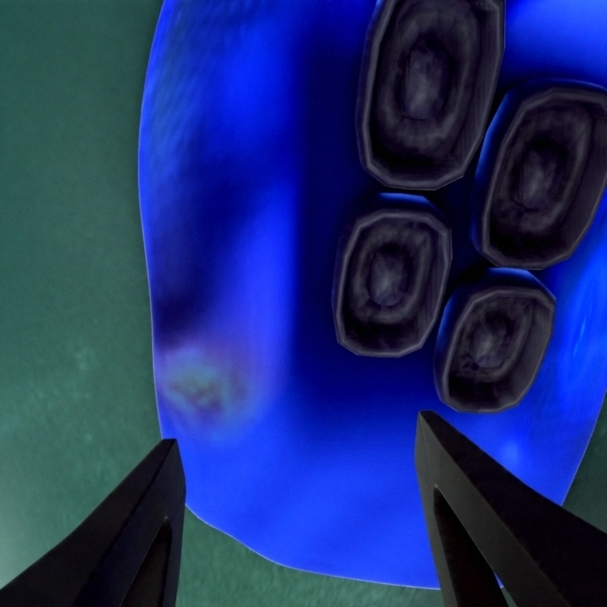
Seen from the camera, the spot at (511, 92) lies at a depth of 13.8 cm.
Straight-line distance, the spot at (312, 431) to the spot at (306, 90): 11.9 cm.
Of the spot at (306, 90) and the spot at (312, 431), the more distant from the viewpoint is the spot at (312, 431).
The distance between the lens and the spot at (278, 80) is 14.0 cm.
